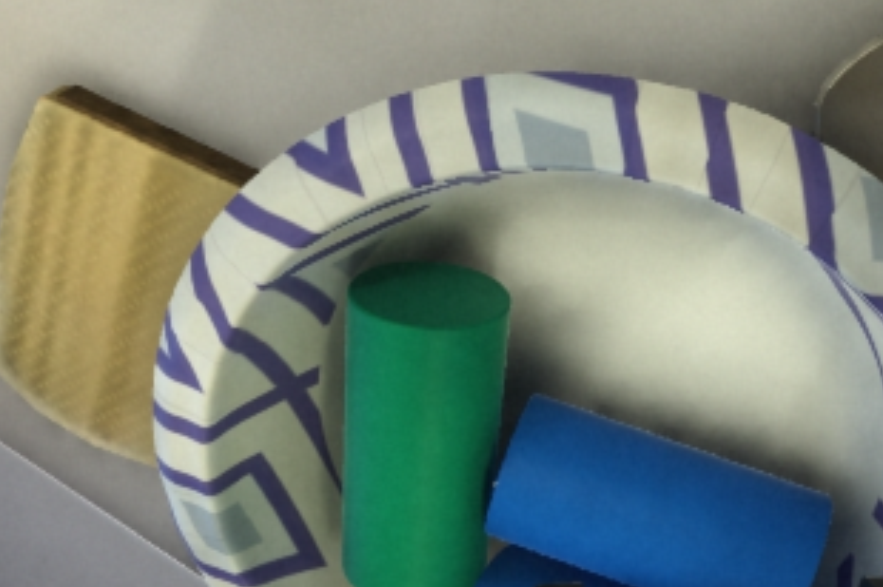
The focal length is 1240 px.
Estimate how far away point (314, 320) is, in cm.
22.1
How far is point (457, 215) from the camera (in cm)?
21.8
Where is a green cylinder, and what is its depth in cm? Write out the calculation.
Position in the image: (411, 340)
Edges: (345, 429), (497, 440)
Apparent size = √((497 - 345)² + (440 - 429)²) = 152 px
Real size ≈ 2.7 cm
Distance = focal length · real size / apparent size = 1240 · 2.7 / 152 = 22.0 cm
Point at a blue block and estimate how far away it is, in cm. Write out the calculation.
Position in the image: (559, 477)
Edges: (504, 461), (817, 571)
Apparent size = √((817 - 504)² + (571 - 461)²) = 332 px
Real size ≈ 5.8 cm
Distance = focal length · real size / apparent size = 1240 · 5.8 / 332 = 21.7 cm
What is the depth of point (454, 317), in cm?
20.5
